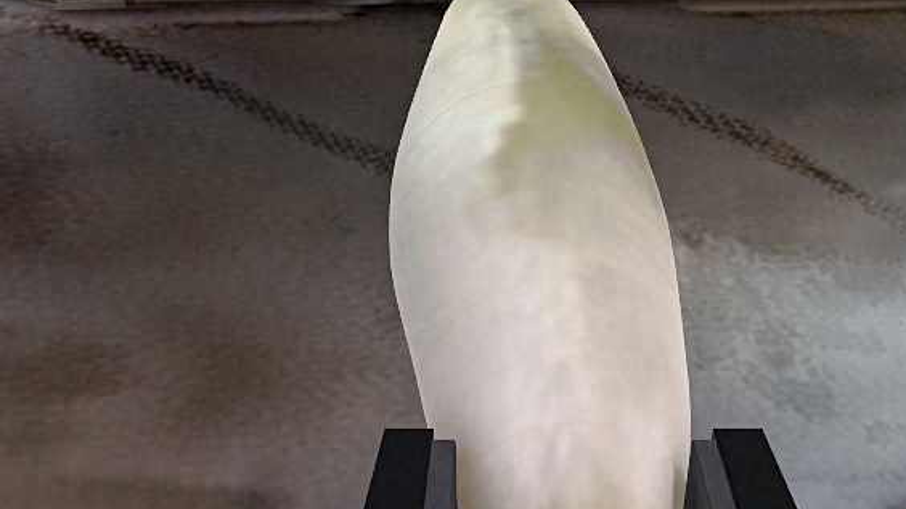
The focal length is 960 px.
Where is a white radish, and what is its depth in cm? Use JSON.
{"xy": [522, 286], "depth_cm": 13.8}
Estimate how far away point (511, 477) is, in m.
0.121
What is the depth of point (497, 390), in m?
0.129
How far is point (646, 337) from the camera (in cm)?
13.8
